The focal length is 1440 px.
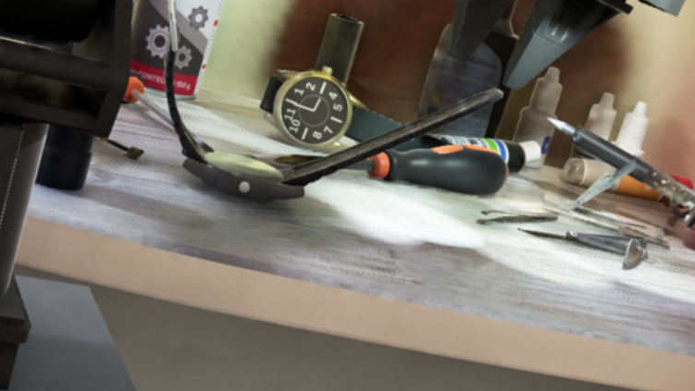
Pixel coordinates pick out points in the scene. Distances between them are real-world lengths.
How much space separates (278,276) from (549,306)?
0.14 m

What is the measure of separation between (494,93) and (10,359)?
0.35m

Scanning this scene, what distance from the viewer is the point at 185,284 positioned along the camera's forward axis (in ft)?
1.95

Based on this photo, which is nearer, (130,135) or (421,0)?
(130,135)

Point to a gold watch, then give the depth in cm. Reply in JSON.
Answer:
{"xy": [311, 114], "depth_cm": 84.8}

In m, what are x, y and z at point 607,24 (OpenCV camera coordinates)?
(0.188, -0.123, 1.038)

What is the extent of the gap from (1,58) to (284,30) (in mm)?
591

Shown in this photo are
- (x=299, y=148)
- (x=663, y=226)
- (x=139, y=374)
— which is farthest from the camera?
(x=663, y=226)

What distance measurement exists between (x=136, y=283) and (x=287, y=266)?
0.06 meters

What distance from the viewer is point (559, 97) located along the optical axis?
104.4 centimetres

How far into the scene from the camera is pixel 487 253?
730 millimetres

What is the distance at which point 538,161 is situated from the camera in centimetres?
101.0

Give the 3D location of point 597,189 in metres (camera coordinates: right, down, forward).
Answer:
(0.155, -0.003, 0.894)

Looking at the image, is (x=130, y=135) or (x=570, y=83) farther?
(x=570, y=83)

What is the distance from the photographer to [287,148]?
33.00 inches

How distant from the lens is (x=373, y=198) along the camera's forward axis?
0.78m

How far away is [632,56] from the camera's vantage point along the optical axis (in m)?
1.05

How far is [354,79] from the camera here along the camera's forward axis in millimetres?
992
